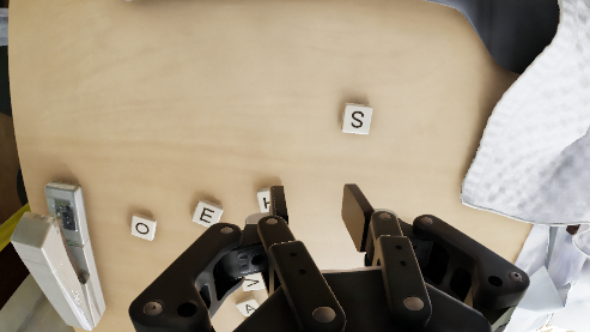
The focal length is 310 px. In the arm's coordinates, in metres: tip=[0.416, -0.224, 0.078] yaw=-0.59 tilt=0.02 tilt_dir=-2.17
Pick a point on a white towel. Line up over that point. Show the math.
White towel: pixel (566, 182)
Spot straight below the gripper: (303, 171)
Offset right in the image ≈ 0.258 m
Offset up in the image ≈ -0.006 m
Image right, in the arm's axes = (cos(yaw), sin(yaw)) = (cos(-0.59), sin(-0.59)) = (0.831, -0.556)
Image up, in the arm's axes = (-sin(yaw), cos(yaw)) = (0.556, 0.831)
Move = offset right * image right + offset up * image up = 0.258 * (0.831, -0.556) + (-0.006) * (0.556, 0.831) = (0.211, -0.148) m
Goal = tip + move = (0.416, -0.224) + (0.211, -0.148) = (0.627, -0.372) m
Distance to move = sqrt(0.211^2 + (-0.148)^2) = 0.258 m
Lined up to begin with (within 0.02 m)? 0.258 >= 0.02, so no
